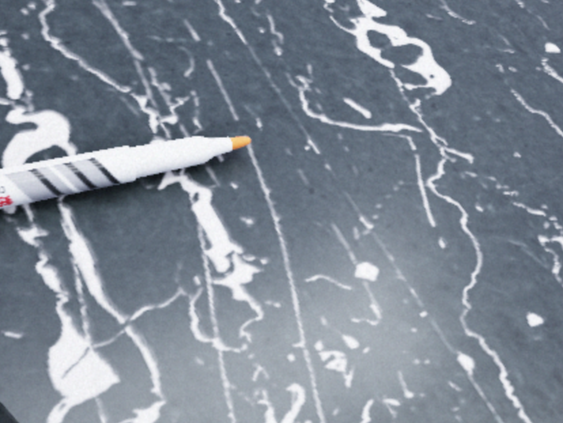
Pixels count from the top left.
closer to camera (the spot at (324,359) vs the spot at (529,189)):
the spot at (324,359)
the spot at (531,169) z-depth:
10.6 in
the spot at (373,263) depth (from camera):
9.3 in
the spot at (351,61) camera distance:
11.4 in
nearer item, the spot at (147,21) vs the spot at (486,295):
the spot at (486,295)
true distance the spot at (486,295) to the spot at (351,61):
3.9 in
